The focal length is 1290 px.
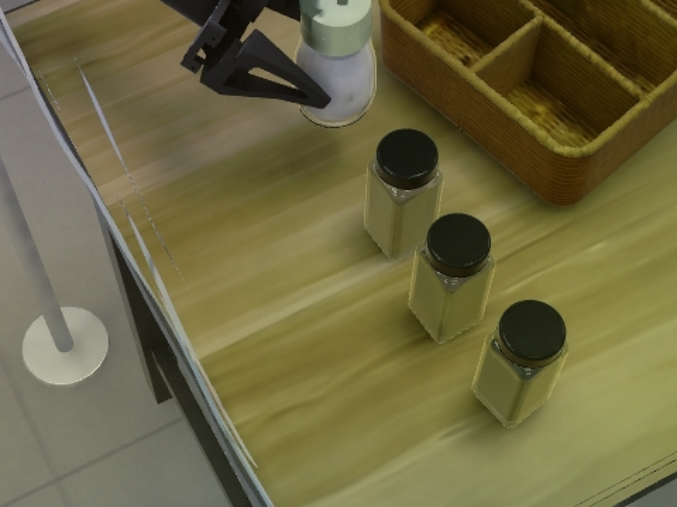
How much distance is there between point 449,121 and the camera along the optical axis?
1.02 meters

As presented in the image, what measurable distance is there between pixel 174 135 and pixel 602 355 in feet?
1.21

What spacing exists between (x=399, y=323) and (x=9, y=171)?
1096mm

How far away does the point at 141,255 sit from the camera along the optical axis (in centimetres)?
96.0

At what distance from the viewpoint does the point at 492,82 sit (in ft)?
3.23

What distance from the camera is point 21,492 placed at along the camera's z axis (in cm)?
164.4

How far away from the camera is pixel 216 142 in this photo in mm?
1010

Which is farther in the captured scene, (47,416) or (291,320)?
(47,416)

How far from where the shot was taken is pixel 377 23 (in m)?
1.07

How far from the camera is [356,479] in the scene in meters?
0.88

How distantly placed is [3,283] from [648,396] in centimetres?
111.6

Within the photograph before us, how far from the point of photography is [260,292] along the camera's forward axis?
0.95 meters

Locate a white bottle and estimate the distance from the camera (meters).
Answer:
(339, 72), 0.882 meters

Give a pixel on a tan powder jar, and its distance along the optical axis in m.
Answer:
[459,299], 0.873 m

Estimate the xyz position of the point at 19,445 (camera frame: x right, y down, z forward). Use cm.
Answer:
(-41.8, 25.2, 167.5)

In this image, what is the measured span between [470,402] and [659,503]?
32.90 inches

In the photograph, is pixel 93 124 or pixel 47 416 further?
pixel 47 416

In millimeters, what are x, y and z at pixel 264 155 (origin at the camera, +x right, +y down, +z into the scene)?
(-58, -77, 1005)

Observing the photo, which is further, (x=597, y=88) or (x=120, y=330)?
(x=120, y=330)
